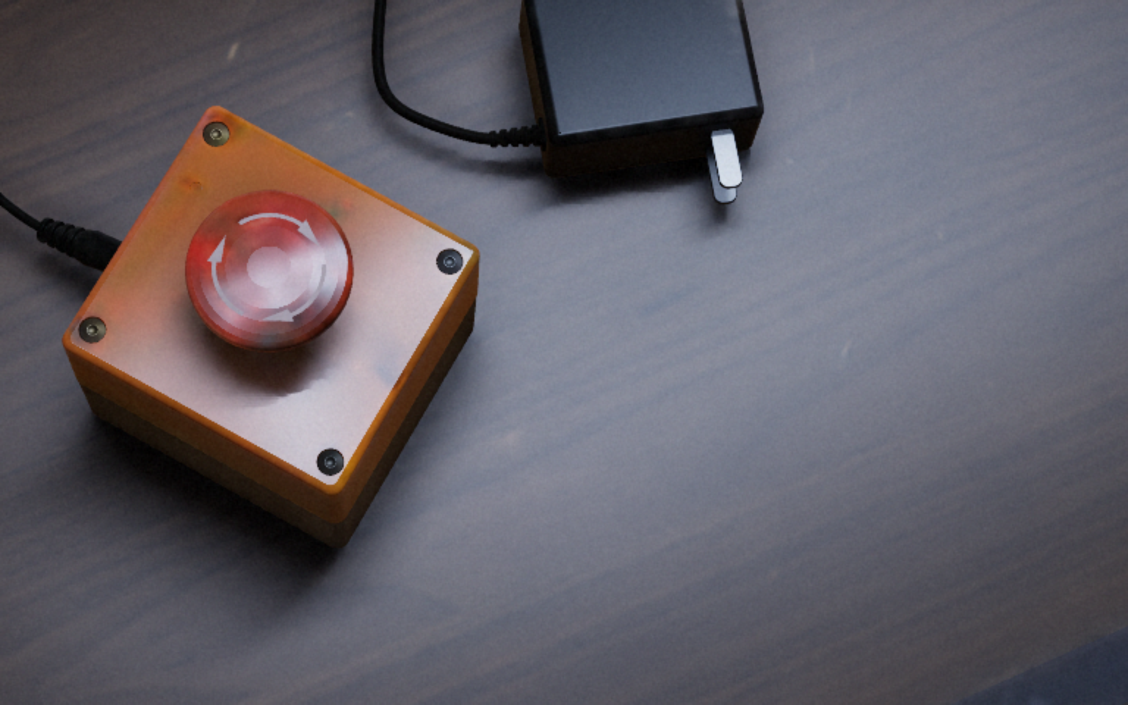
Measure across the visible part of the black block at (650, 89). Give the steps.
True size ~ 6.3 cm
Opposite edges: (526, 70), (763, 107)
Size in the image = sqrt((763 - 526)**2 + (107 - 70)**2) = 240 px
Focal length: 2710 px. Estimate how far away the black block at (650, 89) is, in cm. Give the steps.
Depth = focal length * true size / size in the image = 2710 * 6.3 / 240 = 71.1 cm
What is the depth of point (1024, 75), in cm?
74.0
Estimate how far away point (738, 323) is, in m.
0.72
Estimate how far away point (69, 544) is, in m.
0.69
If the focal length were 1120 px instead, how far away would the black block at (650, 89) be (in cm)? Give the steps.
Depth = focal length * true size / size in the image = 1120 * 6.3 / 240 = 29.4 cm
